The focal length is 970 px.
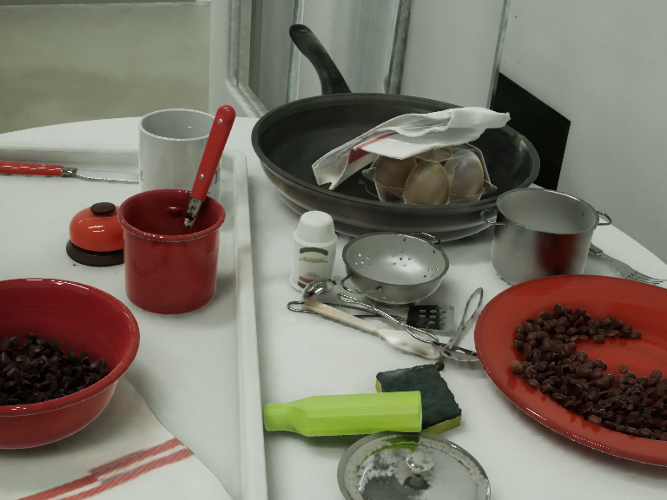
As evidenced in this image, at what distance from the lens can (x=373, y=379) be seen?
0.778m

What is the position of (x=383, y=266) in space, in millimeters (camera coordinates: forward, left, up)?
(913, -47, -16)

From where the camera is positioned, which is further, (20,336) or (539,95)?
(539,95)

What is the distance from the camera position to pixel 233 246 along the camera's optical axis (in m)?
0.932

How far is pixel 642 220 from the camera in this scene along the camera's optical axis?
119.1 centimetres

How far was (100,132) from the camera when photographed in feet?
3.840

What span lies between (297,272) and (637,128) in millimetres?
529

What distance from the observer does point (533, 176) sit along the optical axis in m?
1.006

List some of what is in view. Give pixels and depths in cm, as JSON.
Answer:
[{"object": "red mug", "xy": [186, 263], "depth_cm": 79.9}, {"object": "metal container", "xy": [537, 234], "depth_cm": 88.5}, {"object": "white bottle", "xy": [307, 263], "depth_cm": 86.8}, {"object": "white towel", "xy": [362, 151], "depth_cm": 103.2}]

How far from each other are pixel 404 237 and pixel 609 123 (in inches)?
17.81

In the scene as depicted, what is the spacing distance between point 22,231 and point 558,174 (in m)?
0.747

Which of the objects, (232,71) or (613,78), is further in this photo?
(232,71)

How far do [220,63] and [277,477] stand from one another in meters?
2.029

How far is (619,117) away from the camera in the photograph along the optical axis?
3.982 feet

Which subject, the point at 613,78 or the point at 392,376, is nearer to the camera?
the point at 392,376

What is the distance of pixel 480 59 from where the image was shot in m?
1.546

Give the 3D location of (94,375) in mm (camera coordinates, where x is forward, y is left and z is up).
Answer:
(714, 176, -93)

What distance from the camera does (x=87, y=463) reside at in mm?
652
